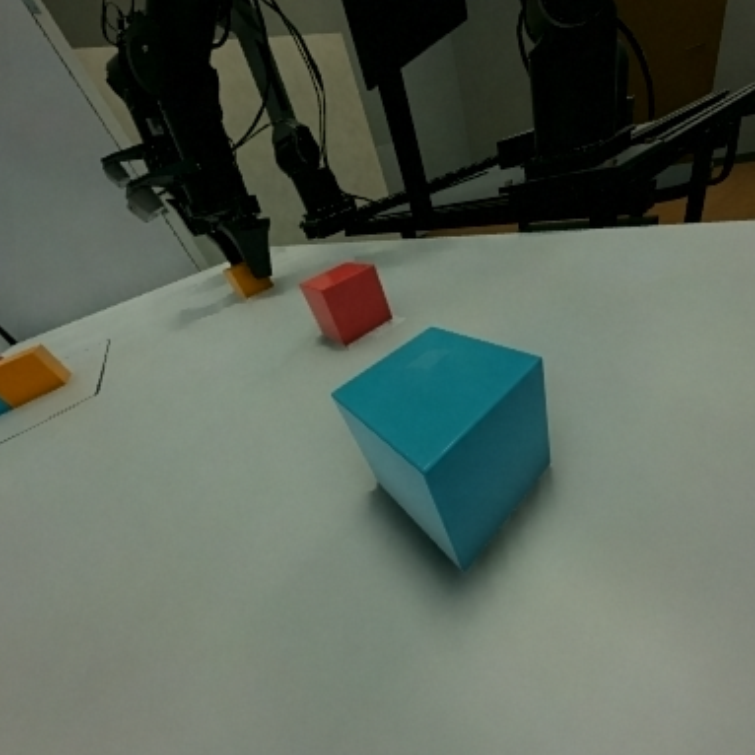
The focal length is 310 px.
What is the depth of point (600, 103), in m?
0.274
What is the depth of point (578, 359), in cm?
12.7
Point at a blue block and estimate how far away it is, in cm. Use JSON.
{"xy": [446, 438], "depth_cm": 6.0}
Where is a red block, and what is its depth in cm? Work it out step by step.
Location: (351, 314)
Edge pixels: (315, 318), (382, 285)
Apparent size = √((382 − 315)² + (318 − 285)²) = 75 px
Real size ≈ 5.2 cm
Depth = focal length × real size ÷ apparent size = 310 × 5.2 ÷ 75 = 21.5 cm
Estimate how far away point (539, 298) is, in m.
0.181
